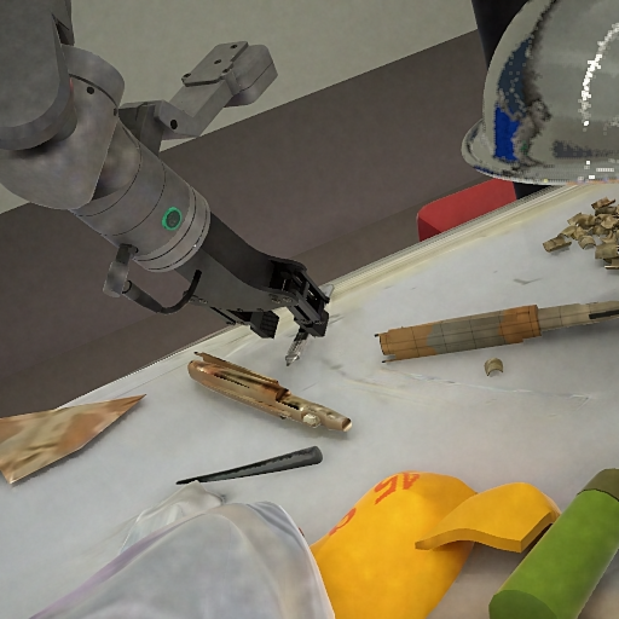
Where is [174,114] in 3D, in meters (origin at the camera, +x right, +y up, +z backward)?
(-0.080, 0.117, -0.902)

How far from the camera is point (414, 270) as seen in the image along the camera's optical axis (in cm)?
112.0

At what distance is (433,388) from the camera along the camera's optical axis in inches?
36.96

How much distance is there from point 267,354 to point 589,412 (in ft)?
0.88

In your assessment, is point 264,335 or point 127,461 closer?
point 127,461

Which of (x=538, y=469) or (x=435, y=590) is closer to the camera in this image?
(x=435, y=590)

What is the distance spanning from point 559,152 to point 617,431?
0.17 m

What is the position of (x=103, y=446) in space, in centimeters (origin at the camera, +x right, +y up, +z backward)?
(-13.4, -8.9, -98.4)

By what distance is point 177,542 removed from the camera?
59.8cm

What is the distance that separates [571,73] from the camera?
2.507 ft

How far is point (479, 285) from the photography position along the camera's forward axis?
106.3 centimetres

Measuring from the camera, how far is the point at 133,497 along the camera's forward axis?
35.83 inches

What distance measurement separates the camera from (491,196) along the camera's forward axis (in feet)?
6.76

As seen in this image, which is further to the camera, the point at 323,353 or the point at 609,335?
the point at 323,353

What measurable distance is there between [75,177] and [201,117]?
0.14 m

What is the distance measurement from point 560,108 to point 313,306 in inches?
11.19

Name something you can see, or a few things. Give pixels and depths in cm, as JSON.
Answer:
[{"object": "flat brown shard", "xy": [57, 426], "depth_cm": 101.8}, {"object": "black pen", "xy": [243, 472], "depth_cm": 89.9}]

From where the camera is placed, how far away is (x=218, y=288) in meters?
0.98
